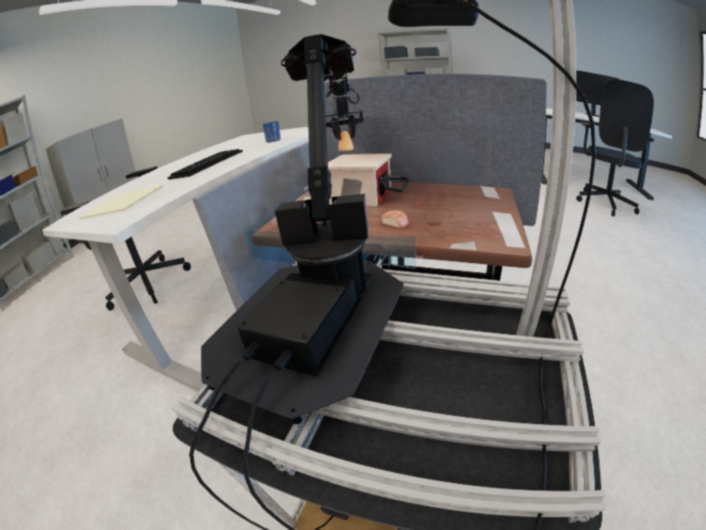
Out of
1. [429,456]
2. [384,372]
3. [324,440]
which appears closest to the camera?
[429,456]

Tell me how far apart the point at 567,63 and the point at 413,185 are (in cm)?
67.5

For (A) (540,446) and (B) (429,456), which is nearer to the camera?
(A) (540,446)

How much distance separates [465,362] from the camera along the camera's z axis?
36.3 centimetres

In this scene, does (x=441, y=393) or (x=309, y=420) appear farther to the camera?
(x=441, y=393)

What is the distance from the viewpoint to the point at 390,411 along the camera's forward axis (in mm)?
282

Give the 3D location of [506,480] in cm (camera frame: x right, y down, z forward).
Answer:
(14.1, 19.9, 22.7)

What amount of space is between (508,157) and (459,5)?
640 mm

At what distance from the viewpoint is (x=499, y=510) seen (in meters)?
0.181

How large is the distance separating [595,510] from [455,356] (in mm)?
246

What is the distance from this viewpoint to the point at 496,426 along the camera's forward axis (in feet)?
0.805

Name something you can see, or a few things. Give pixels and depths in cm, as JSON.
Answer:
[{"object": "drawer", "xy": [383, 173], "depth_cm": 78.1}, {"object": "computer keyboard", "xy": [187, 169], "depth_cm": 107.2}]

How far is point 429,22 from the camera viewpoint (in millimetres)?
234

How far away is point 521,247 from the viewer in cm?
52.9

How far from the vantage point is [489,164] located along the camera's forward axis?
0.799 m

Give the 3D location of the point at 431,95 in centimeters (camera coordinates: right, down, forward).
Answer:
(20.8, -44.9, 75.5)

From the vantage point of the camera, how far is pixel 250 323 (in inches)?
12.64

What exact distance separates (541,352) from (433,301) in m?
0.185
